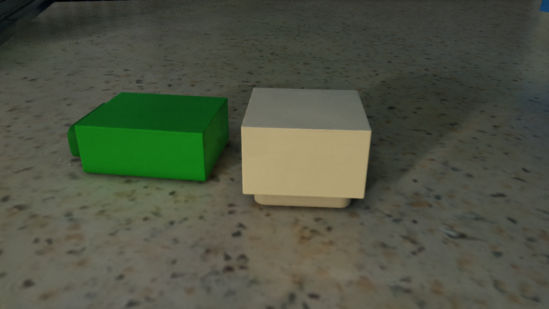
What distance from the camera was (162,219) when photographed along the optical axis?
11.6cm

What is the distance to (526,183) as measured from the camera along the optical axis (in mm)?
136

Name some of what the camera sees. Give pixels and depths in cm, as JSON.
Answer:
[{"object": "green toy brick", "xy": [133, 126], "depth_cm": 13.0}, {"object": "small beige toy brick", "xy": [312, 156], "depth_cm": 11.2}]

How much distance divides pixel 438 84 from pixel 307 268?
157mm

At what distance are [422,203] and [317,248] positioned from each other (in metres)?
0.037

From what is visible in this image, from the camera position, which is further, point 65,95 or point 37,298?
point 65,95

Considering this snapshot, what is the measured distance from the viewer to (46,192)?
128 mm

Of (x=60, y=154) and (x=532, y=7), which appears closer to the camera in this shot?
(x=60, y=154)

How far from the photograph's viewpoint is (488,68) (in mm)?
253

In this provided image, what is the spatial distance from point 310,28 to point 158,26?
0.395 ft

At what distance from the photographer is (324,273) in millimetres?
99

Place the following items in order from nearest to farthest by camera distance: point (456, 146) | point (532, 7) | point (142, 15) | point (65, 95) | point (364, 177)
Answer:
point (364, 177), point (456, 146), point (65, 95), point (142, 15), point (532, 7)

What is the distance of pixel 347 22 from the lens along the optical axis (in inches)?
14.96

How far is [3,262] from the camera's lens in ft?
0.330

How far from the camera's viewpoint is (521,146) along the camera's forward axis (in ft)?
0.524

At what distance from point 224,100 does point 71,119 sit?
68 millimetres

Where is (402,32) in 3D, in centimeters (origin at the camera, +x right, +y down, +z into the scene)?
(9.8, -9.3, 34.4)

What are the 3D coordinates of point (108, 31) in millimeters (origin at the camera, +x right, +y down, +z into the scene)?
(-123, -91, 335)
